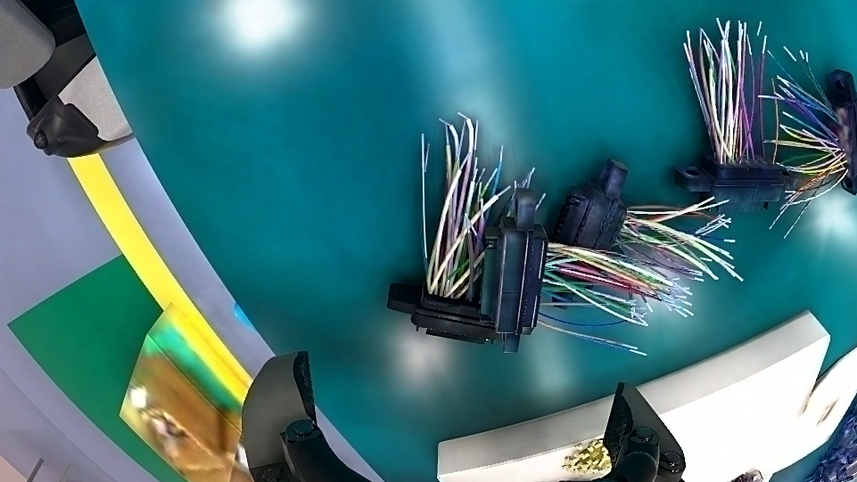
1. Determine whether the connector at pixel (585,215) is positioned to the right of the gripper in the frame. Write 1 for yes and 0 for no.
1
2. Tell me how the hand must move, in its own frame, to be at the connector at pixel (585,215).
Right: 7cm; up: 6cm; forward: 6cm.
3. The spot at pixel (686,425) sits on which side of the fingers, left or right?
Right.
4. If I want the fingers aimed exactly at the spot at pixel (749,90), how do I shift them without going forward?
Right: 18cm; up: 14cm.
